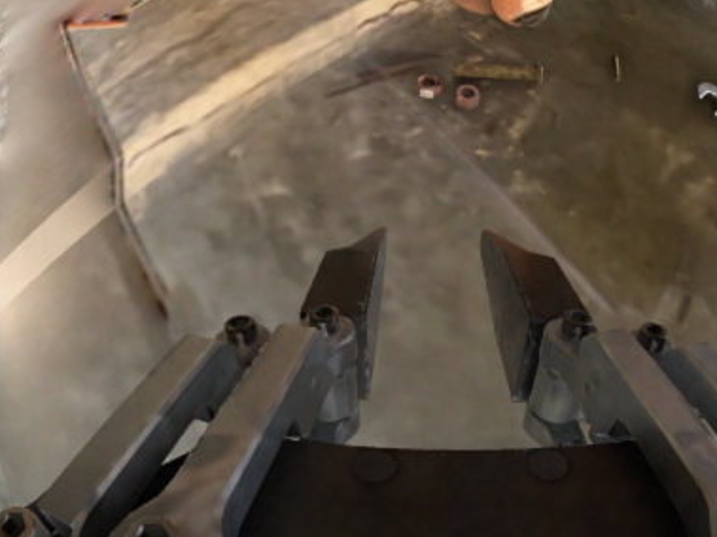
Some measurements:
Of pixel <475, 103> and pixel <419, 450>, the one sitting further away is pixel <475, 103>.
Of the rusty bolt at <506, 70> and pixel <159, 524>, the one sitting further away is the rusty bolt at <506, 70>.
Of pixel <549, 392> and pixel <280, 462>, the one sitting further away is pixel <549, 392>.
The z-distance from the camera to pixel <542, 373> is 0.07 m.
